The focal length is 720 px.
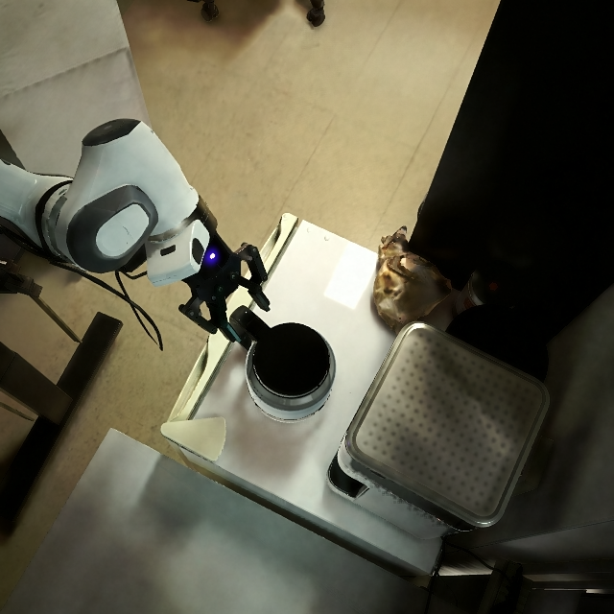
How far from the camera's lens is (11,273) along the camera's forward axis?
4.136 feet

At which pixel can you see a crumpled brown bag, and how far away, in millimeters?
(423, 288), 1263 millimeters

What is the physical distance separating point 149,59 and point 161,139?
0.331 metres

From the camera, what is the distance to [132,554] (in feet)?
4.181

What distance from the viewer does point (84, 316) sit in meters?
2.165

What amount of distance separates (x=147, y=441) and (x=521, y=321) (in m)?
1.254

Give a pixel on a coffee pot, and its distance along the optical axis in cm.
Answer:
(296, 385), 109.5 cm

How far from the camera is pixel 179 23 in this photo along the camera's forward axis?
256.6 centimetres

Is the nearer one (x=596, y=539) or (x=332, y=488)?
(x=596, y=539)

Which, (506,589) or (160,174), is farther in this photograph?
(506,589)

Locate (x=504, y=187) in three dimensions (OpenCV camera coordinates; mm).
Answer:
(284, -172, 1033)

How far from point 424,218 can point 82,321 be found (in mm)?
1310

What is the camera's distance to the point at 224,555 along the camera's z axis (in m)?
1.280

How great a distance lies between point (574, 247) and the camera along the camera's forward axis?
1.086 metres

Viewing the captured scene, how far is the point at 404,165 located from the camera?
94.33 inches

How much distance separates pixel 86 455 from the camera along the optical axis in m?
2.020

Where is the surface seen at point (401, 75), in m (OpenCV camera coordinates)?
(0.333, -0.816, 2.525)

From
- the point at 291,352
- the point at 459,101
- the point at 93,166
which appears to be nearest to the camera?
the point at 93,166

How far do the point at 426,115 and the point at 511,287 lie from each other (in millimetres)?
1434
